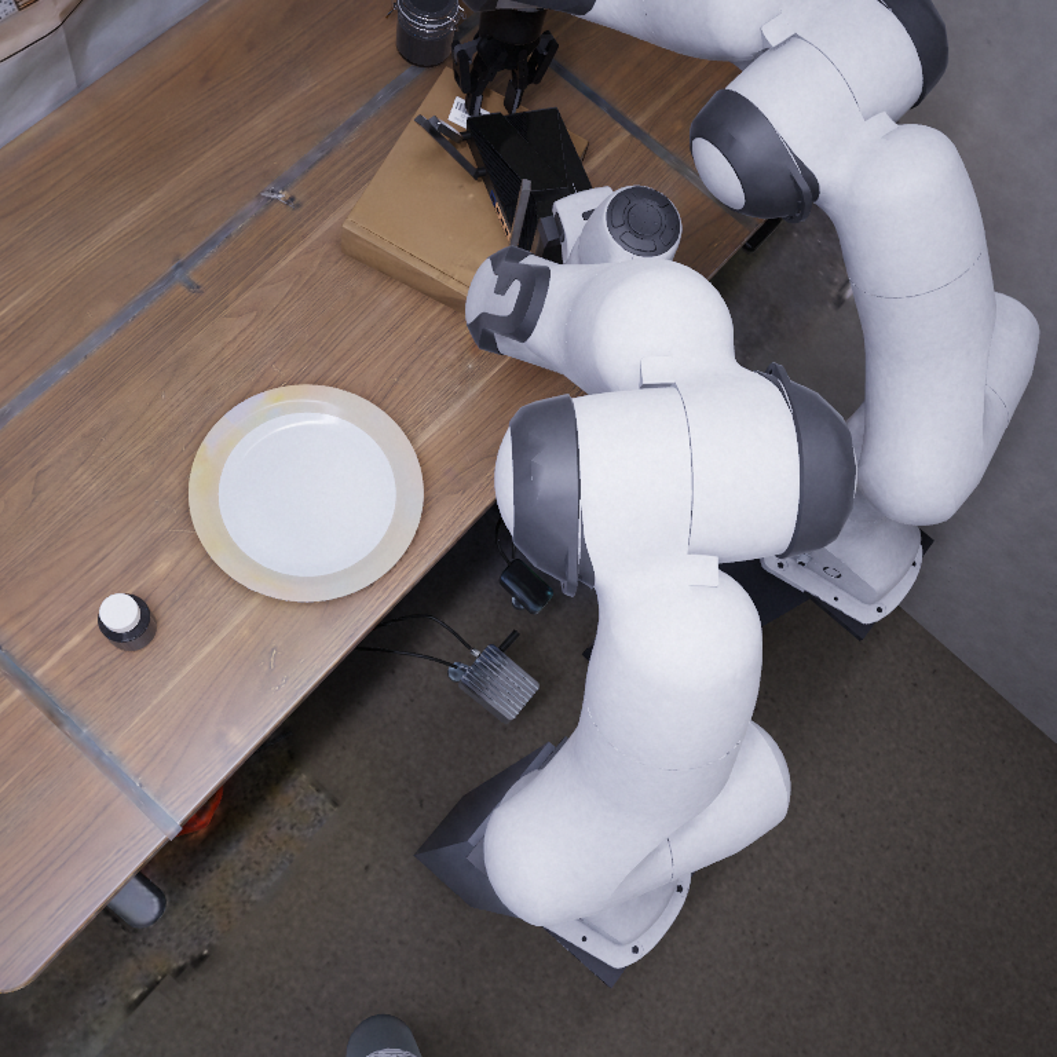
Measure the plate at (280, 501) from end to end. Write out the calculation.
True span ~ 26.2 cm
Opposite edges: (188, 492), (423, 492)
Apparent span = 423 - 188 = 235 px
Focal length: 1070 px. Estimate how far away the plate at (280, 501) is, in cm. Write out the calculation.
Depth = focal length * true span / apparent span = 1070 * 26.2 / 235 = 119.3 cm
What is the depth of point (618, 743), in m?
0.675
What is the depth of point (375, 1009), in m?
1.883
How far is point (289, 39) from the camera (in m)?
1.428
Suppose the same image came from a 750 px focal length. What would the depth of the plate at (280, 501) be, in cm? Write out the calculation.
Depth = focal length * true span / apparent span = 750 * 26.2 / 235 = 83.6 cm
